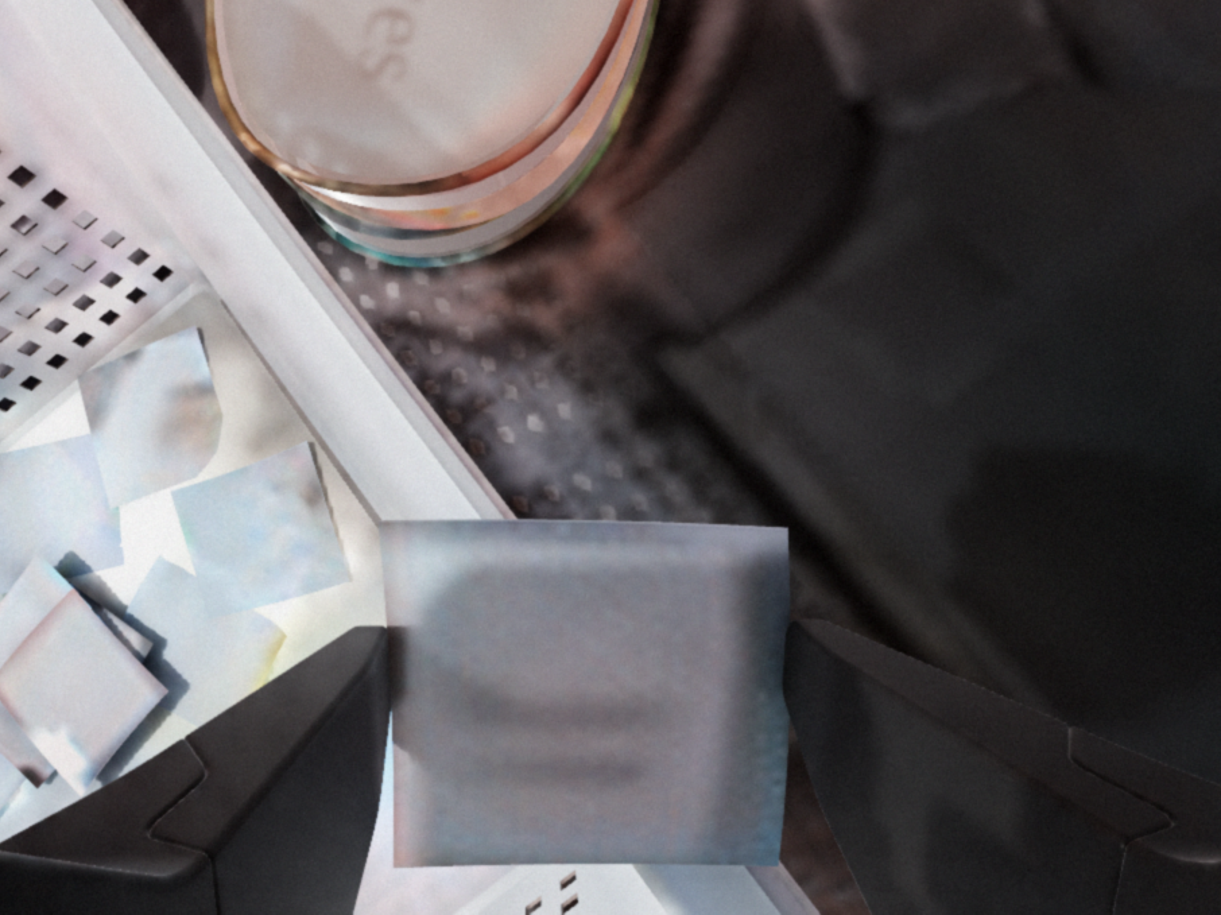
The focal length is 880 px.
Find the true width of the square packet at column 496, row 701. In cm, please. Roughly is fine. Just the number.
5

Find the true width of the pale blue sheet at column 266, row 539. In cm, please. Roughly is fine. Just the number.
5

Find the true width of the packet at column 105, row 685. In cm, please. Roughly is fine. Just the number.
4

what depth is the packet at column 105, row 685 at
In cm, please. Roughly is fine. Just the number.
28

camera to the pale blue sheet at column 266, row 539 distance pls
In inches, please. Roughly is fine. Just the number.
11

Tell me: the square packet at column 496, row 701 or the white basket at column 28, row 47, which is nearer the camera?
square packet

